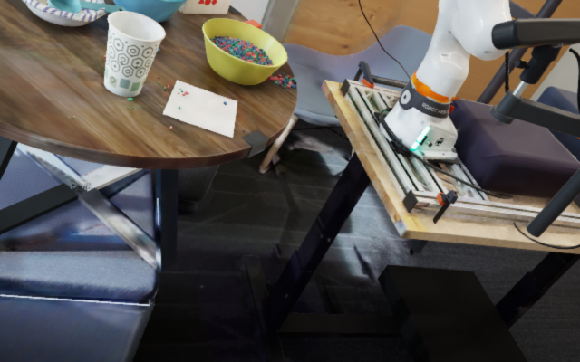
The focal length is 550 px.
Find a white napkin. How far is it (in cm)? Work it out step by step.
Position in the image: (217, 115)
Edge pixels: (169, 96), (234, 119)
Span in pixels = sqrt((234 - 169)**2 + (119 - 96)**2) = 69 px
Physical span ~ 11.9 cm
Depth = focal length * physical span / span in pixels = 550 * 11.9 / 69 = 94.9 cm
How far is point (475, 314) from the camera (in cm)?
215.4
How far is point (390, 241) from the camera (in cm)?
269.9
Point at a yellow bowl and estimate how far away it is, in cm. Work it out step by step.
Position in the image: (250, 73)
Edge pixels: (204, 34), (275, 70)
Span in pixels = sqrt((275 - 204)**2 + (70 - 34)**2) = 80 px
Physical span ~ 15.1 cm
Depth = focal length * physical span / span in pixels = 550 * 15.1 / 80 = 103.8 cm
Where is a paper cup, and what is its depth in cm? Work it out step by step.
Position in the image: (129, 40)
Edge pixels: (132, 96), (137, 13)
Span in pixels = sqrt((137 - 132)**2 + (96 - 13)**2) = 83 px
Physical span ~ 13.4 cm
Depth = focal length * physical span / span in pixels = 550 * 13.4 / 83 = 88.8 cm
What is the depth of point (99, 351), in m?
1.303
